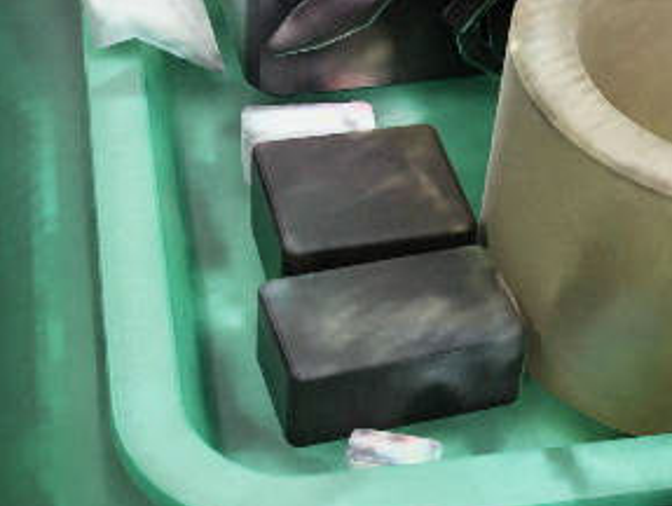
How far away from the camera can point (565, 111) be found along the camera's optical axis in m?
0.29

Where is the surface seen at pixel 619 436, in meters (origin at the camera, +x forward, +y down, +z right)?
(0.320, 0.035, 0.054)

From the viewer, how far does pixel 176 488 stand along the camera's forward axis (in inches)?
11.05

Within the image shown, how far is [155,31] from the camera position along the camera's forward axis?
37.4 centimetres

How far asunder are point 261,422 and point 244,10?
108 millimetres

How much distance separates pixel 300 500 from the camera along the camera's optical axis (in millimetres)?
279

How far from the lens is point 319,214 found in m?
0.33

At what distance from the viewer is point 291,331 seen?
31.0 cm

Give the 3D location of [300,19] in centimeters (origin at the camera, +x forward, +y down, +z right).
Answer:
(36.3, -5.1, -0.8)

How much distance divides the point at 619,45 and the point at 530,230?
0.06 meters

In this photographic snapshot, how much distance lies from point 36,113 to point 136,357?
10.8 centimetres

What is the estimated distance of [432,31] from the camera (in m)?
0.39

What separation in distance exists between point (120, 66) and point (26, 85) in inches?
1.64

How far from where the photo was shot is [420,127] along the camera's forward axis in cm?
35.2
